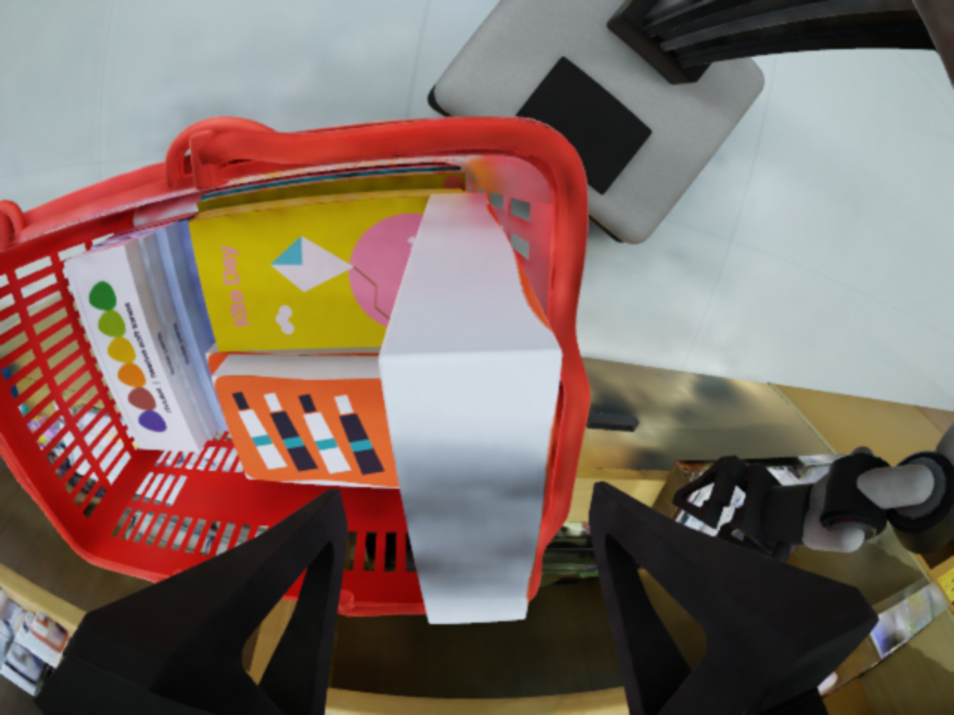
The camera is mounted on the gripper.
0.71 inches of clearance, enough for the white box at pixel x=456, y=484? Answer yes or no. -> no
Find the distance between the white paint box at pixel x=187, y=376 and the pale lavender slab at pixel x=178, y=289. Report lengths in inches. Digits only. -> 3
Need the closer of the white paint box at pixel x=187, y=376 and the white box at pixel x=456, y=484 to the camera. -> white box
